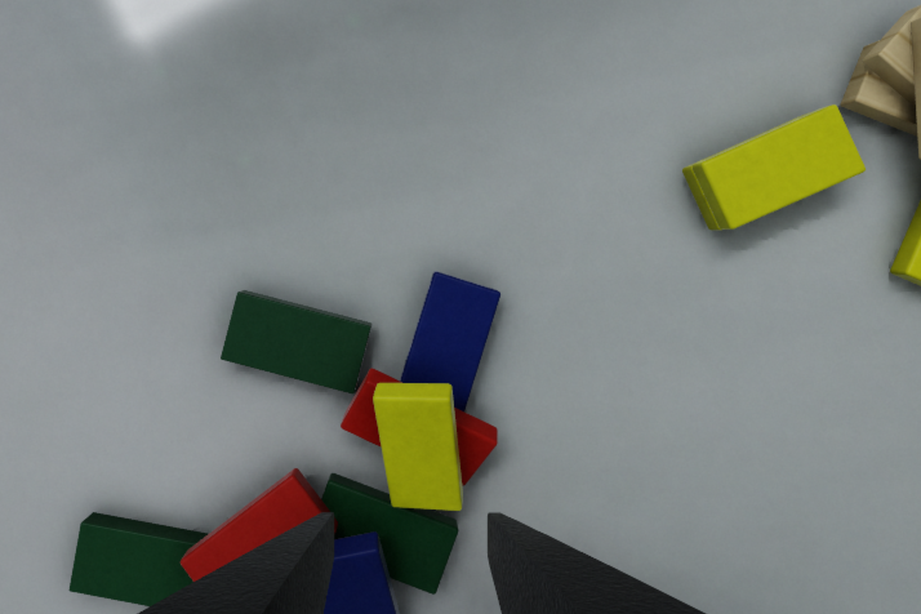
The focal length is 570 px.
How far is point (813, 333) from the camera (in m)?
0.176
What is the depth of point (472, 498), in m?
0.178
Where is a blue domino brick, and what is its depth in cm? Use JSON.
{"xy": [449, 351], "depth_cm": 17.1}
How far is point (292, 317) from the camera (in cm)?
17.2
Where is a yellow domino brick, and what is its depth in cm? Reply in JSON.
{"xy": [422, 427], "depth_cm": 15.4}
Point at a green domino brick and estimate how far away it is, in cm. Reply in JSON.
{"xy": [317, 339], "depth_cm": 17.2}
